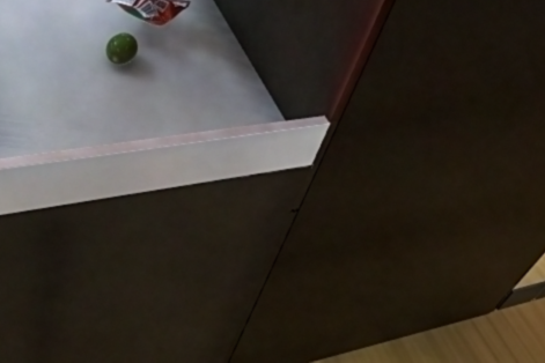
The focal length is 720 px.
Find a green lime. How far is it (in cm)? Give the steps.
Pixel: (117, 52)
Edges: (105, 48), (137, 48)
Apparent span = 137 - 105 = 32 px
Real span ≈ 5.9 cm
Depth = focal length × real span / apparent span = 720 × 5.9 / 32 = 132.8 cm
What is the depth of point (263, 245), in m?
1.398
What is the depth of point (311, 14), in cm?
120.9
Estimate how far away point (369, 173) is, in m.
1.345
